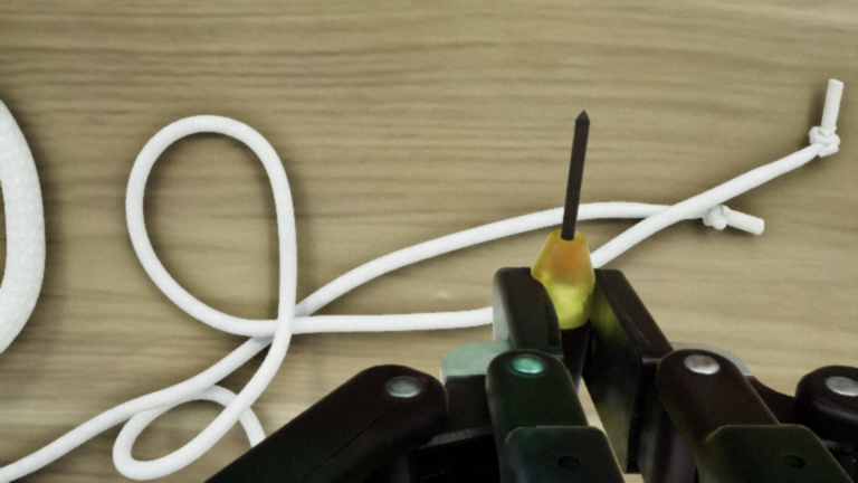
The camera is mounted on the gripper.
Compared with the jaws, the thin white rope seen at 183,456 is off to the left.
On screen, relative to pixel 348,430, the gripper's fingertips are higher.
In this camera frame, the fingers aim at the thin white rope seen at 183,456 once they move down.
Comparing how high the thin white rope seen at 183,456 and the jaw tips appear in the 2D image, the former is lower.
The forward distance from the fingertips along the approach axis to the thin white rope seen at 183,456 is 4.3 inches.
